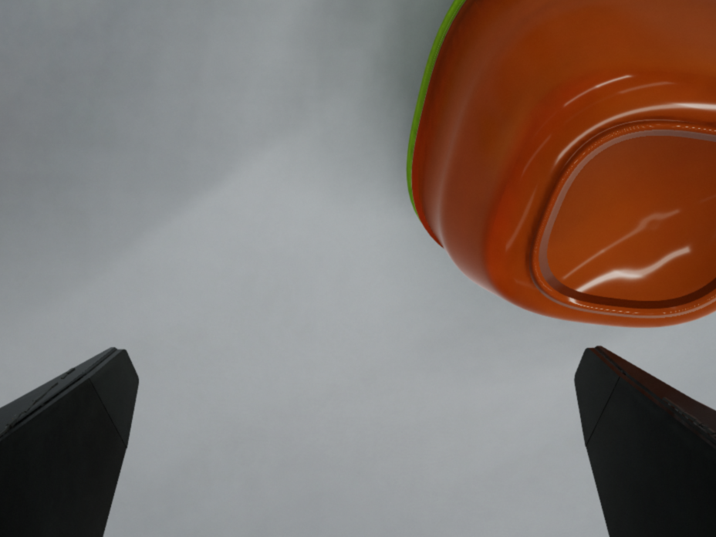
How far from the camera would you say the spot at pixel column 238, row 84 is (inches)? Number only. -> 9.2
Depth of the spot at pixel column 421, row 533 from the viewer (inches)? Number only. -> 15.4
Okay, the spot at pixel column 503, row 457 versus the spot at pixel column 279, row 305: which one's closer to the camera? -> spot at pixel column 279, row 305
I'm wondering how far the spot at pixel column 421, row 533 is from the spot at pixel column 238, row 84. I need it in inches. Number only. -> 10.0
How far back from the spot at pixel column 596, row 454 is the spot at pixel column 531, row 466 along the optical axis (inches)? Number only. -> 8.5
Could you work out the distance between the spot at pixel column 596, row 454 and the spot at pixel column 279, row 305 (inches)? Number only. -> 6.6
